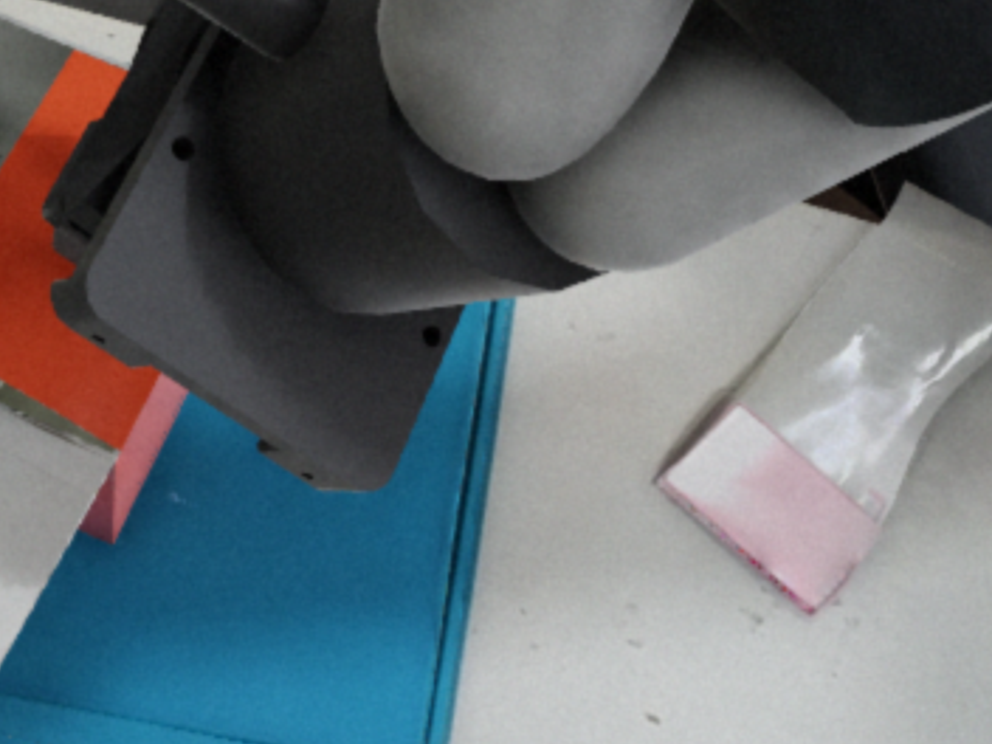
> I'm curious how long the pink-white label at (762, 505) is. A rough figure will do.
6 centimetres
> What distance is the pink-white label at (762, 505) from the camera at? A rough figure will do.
45 centimetres
